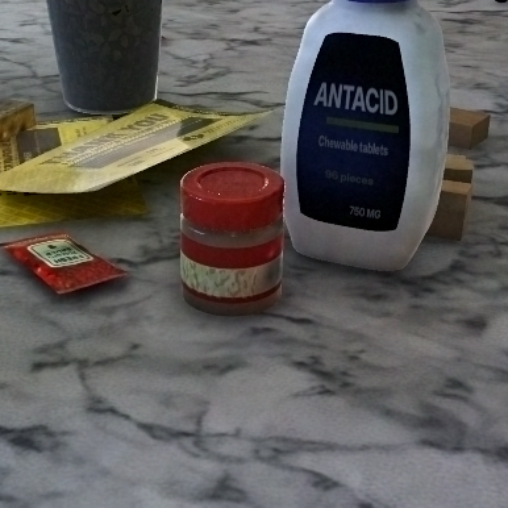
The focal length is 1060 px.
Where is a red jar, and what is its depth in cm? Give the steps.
Location: (241, 277)
Edges: (180, 264), (282, 266)
Apparent size = √((282 - 180)² + (266 - 264)²) = 102 px
Physical size ≈ 4.4 cm
Depth = focal length · physical size / apparent size = 1060 · 4.4 / 102 = 45.7 cm
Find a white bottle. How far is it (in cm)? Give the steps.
Location: (348, 78)
Edges: (356, 267), (374, 4)
Apparent size = √((374 - 356)² + (267 - 4)²) = 264 px
Physical size ≈ 11.7 cm
Depth = focal length · physical size / apparent size = 1060 · 11.7 / 264 = 47.0 cm
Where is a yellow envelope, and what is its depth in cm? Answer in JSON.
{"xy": [101, 146], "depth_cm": 60.6}
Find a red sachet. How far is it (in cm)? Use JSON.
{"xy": [67, 261], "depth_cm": 48.9}
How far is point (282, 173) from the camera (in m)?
0.49
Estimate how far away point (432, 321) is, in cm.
44.5
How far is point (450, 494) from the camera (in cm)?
34.8
